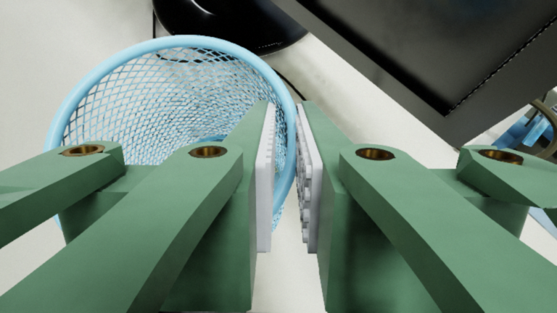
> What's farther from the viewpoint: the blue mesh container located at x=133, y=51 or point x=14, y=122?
point x=14, y=122
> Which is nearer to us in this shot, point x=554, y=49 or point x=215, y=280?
point x=215, y=280
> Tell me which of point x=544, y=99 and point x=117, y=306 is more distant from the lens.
point x=544, y=99
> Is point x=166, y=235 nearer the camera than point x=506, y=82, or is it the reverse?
point x=166, y=235
